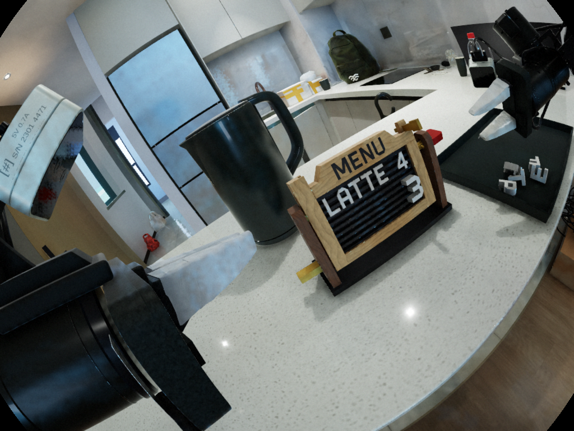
camera depth of the point at (329, 175) = 24 cm
the point at (193, 65) distance from viewpoint = 133 cm
lens-to-black electric kettle at (237, 175) distance = 34 cm
the point at (454, 391) z distance from camera = 54 cm
the cabinet door at (338, 111) compared to the panel at (370, 211), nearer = the panel
3D distance between the point at (193, 65) and the cabinet door at (338, 111) = 113 cm
the backpack at (351, 68) depth value = 142 cm
